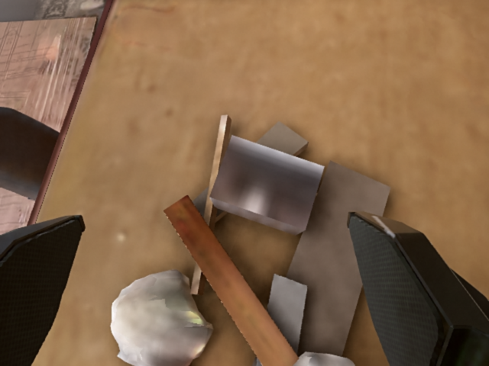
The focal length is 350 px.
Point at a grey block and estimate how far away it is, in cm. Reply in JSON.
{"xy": [250, 179], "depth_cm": 17.9}
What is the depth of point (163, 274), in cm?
18.5
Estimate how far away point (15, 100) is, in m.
1.259
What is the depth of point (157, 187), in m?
0.227
